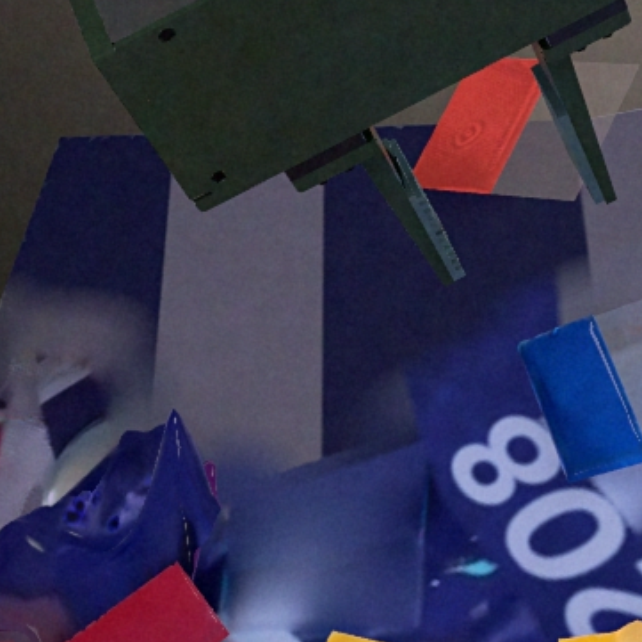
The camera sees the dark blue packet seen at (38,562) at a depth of 73.7 cm.
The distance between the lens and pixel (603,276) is 74.9 cm.
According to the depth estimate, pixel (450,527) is 70.8 cm from the camera.
